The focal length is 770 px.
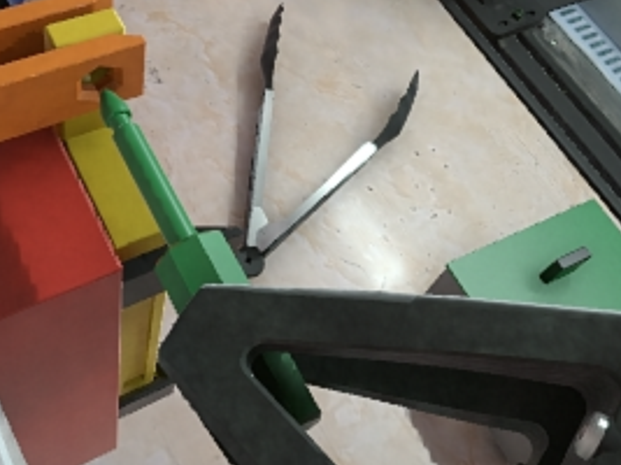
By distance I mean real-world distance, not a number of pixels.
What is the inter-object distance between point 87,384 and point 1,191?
2.93 inches

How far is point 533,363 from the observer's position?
111 millimetres

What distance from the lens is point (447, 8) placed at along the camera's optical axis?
2.455 feet

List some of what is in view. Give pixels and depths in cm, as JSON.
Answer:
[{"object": "green toy", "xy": [191, 261], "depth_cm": 13.5}]

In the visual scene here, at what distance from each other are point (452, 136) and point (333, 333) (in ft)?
1.881

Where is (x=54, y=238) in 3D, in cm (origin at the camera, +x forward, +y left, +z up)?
(16.2, 5.6, -0.1)

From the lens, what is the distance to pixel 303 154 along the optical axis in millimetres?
629

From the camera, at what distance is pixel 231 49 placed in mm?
665

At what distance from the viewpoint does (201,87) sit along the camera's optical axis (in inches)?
25.16

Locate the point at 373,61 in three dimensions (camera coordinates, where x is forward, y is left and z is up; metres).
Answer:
(0.694, -0.054, 0.154)

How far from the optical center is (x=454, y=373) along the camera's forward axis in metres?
0.142

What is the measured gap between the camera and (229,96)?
641mm

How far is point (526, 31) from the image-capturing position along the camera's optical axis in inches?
29.60
